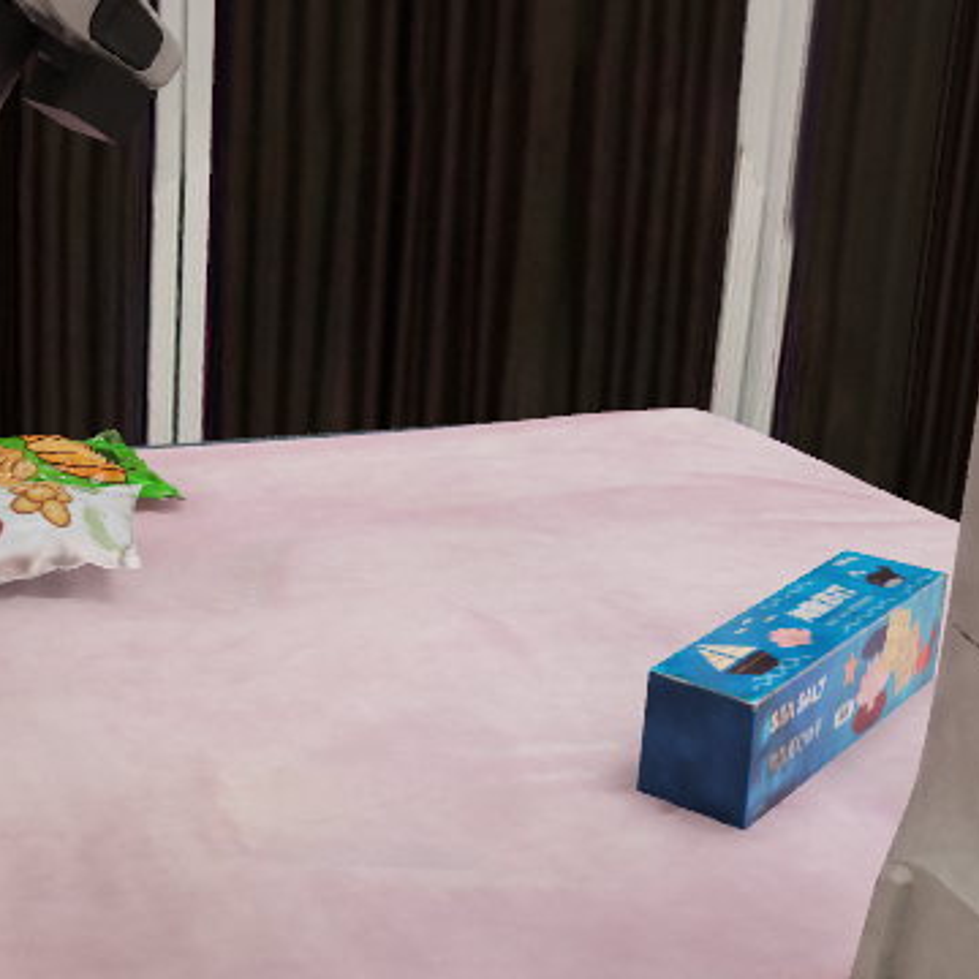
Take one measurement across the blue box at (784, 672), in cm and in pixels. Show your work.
Actual span ≈ 7.2 cm
Endpoints: (738, 615), (845, 748)
Apparent span = √((845 − 738)² + (748 − 615)²) = 171 px
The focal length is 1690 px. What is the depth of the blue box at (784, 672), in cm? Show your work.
Depth = focal length × actual span / apparent span = 1690 × 7.2 / 171 = 71.2 cm
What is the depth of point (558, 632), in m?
0.852
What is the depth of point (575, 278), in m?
1.437
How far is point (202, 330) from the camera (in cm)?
146.1
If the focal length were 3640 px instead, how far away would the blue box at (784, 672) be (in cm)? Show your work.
Depth = focal length × actual span / apparent span = 3640 × 7.2 / 171 = 153.3 cm
